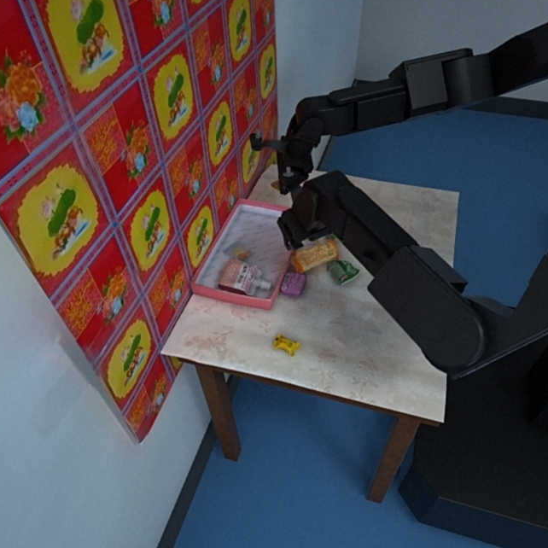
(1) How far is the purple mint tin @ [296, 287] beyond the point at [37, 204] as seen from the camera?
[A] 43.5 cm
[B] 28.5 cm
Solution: [A] 43.5 cm
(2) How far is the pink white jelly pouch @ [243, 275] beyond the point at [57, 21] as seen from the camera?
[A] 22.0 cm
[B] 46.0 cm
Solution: [B] 46.0 cm
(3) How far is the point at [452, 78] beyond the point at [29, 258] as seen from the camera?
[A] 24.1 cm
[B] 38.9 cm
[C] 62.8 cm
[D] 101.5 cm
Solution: [B] 38.9 cm
